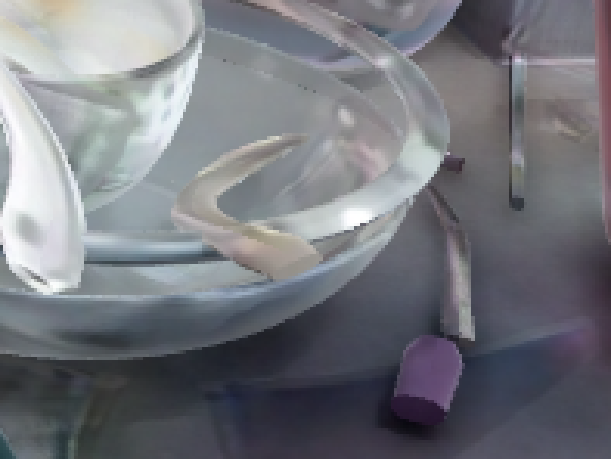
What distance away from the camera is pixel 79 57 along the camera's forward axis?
608 mm

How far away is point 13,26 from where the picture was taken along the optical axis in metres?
0.595

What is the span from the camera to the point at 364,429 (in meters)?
0.518

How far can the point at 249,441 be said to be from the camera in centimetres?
50.7

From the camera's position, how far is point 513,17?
743mm

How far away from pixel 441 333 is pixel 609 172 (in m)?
0.074

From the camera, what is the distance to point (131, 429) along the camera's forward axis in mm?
506

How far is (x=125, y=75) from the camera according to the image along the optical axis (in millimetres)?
522

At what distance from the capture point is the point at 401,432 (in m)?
0.518

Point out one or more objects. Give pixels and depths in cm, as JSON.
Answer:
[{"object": "small knife", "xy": [429, 395], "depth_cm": 51.7}, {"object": "white utensil", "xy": [44, 209], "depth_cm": 46.6}]

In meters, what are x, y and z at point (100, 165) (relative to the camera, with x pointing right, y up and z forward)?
(-0.052, 0.016, 0.534)

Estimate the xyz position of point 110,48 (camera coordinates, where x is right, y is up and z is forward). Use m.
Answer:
(-0.056, 0.052, 0.603)
